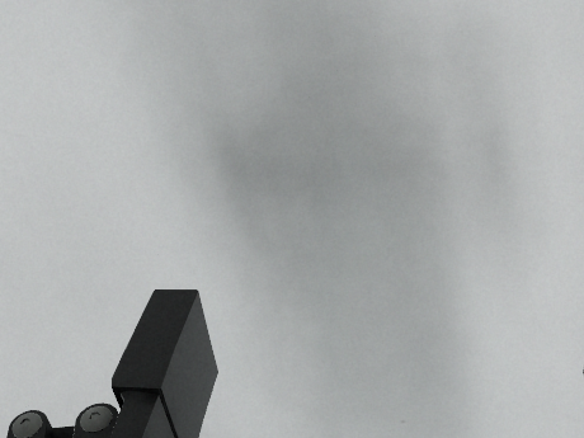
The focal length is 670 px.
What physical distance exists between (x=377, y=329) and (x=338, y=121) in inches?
3.55

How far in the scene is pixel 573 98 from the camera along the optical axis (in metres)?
0.20

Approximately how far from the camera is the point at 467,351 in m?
0.26

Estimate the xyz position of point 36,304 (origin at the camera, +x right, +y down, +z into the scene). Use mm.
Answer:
(-113, 35, 281)

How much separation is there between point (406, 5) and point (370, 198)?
69 mm

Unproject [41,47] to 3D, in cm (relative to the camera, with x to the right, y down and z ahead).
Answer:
(-8.7, -5.9, 21.8)

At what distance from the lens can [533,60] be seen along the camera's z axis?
0.20 metres

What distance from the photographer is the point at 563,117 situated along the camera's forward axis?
0.674 ft

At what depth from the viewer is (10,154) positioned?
9.53 inches

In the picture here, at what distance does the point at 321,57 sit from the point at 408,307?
0.10m

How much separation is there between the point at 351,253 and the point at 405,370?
63 millimetres

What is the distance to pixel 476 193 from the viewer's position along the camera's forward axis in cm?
22.5

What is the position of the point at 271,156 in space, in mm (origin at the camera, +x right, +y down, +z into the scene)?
(-7, -21, 229)

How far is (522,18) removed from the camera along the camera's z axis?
0.19 metres

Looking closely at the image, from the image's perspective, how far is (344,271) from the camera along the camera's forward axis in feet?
0.82

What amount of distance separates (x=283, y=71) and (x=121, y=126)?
61 mm

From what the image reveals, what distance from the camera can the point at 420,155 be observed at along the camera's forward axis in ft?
0.72
